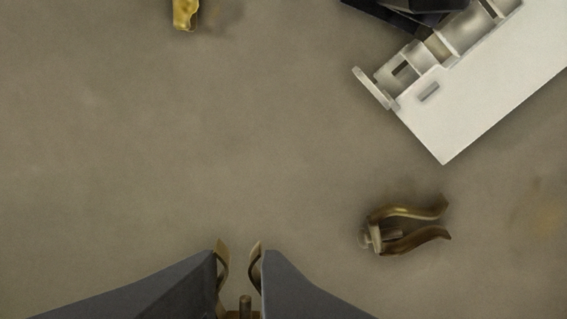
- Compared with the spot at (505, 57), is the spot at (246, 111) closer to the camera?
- Nope.
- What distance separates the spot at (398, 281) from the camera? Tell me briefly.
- The estimated depth of the spot at (398, 281) from the camera is 13.6 centimetres.
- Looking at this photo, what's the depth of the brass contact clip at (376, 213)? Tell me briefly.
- In camera coordinates, the brass contact clip at (376, 213) has a depth of 12.7 centimetres.
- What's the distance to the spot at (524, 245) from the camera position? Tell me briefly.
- The spot at (524, 245) appears at a camera distance of 13.3 centimetres.
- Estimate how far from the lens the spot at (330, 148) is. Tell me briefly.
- The spot at (330, 148) appears at a camera distance of 12.4 centimetres.
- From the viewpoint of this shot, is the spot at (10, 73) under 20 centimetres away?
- Yep.
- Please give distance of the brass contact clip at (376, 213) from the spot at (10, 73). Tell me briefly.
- Between the brass contact clip at (376, 213) and the spot at (10, 73), the distance is 9.2 centimetres.
